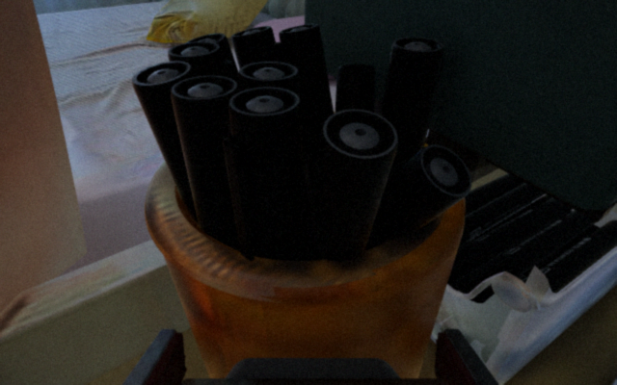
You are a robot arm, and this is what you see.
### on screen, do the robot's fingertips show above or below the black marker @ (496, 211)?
below

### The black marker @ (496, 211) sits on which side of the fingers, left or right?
right

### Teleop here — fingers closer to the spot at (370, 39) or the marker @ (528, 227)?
spot at (370, 39)

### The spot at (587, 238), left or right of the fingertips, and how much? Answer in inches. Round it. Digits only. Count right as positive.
+6

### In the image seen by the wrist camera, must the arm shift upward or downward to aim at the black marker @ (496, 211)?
up

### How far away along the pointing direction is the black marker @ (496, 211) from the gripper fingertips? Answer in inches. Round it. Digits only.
4

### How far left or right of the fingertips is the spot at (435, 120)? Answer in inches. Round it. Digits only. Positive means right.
+2

